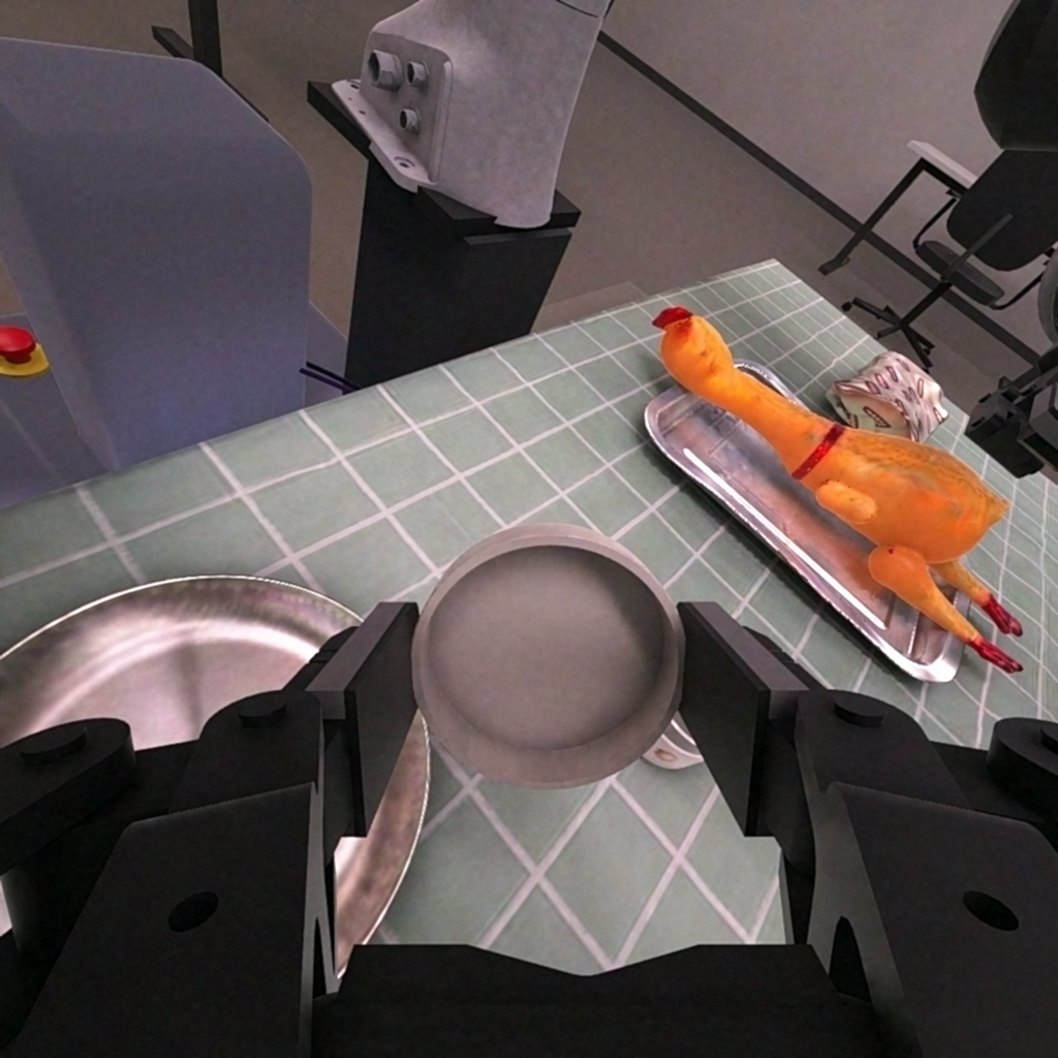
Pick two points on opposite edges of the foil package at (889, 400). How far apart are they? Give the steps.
Physical size ≈ 9.5 cm
Edge pixels: (857, 373), (929, 434)
Size in pixels = √((929 - 857)² + (434 - 373)²) = 94 px
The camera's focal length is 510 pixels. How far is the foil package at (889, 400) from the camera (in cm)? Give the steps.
Distance = focal length × physical size / size in pixels = 510 × 9.5 / 94 = 51.5 cm
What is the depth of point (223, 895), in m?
0.030
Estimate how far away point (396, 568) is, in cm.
22.9
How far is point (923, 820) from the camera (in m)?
0.036
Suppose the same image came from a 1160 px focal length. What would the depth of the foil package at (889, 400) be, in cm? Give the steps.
Distance = focal length × physical size / size in pixels = 1160 × 9.5 / 94 = 117.2 cm
